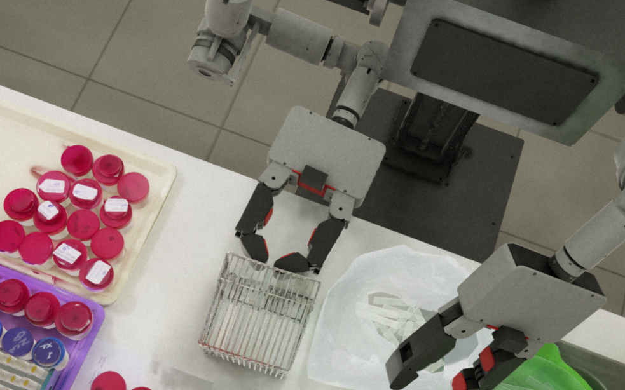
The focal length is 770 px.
Prompt: Tell me the distance between the camera and pixel (171, 79).
Response: 2.5 meters

Prompt: depth of the small pot at (114, 203)
Response: 1.3 meters

Prompt: What's the as-the-crow-flies distance from the metal wire rack at (211, 314) to the small pot at (114, 203)?
Response: 0.3 meters

